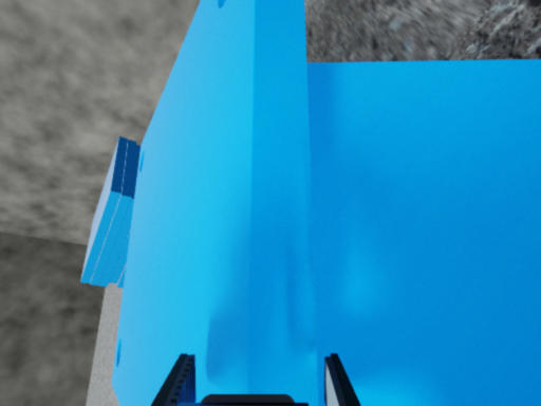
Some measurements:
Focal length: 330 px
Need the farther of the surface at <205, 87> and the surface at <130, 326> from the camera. The surface at <130, 326>, by depth.
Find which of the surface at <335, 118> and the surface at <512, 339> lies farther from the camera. The surface at <335, 118> is further away.
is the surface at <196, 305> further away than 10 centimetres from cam yes
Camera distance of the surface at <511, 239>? Around 12.2 centimetres.
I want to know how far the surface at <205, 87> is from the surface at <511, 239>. Looks like 22.7 centimetres.
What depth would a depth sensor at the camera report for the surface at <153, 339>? Depth: 30.1 centimetres.
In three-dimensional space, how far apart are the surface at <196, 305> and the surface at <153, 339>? About 12.6 centimetres apart.
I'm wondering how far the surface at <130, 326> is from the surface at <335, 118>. Roughly 37.9 centimetres.
